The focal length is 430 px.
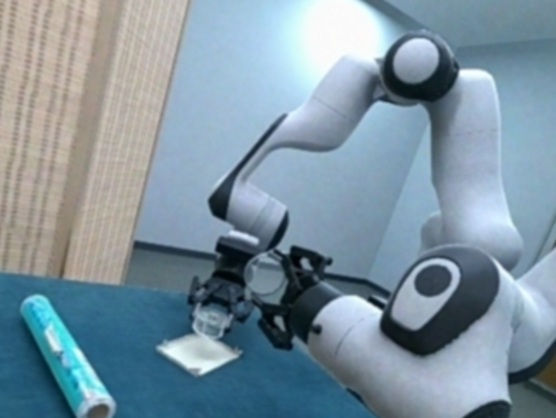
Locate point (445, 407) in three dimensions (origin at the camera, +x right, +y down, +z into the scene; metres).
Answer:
(0.129, 0.158, 0.339)

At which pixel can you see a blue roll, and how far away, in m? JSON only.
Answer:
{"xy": [77, 368], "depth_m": 0.512}

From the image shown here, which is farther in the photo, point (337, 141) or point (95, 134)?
point (95, 134)

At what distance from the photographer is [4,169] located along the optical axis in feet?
2.976

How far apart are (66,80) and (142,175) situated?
0.532 metres

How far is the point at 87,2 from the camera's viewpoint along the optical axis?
949 mm

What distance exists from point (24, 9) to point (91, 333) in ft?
2.216

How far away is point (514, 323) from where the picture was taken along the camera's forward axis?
386 millimetres

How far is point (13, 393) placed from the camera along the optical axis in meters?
0.487

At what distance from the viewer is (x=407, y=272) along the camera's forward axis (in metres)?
0.407

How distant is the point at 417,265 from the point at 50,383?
49.1 centimetres

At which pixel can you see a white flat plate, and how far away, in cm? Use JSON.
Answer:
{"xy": [198, 361], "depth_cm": 72.6}

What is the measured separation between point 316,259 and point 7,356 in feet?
1.510

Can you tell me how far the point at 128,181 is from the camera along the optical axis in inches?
52.69

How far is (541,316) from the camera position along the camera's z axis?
0.431 m

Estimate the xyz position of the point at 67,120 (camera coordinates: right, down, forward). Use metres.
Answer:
(-0.494, -0.201, 0.972)

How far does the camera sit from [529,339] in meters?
0.409
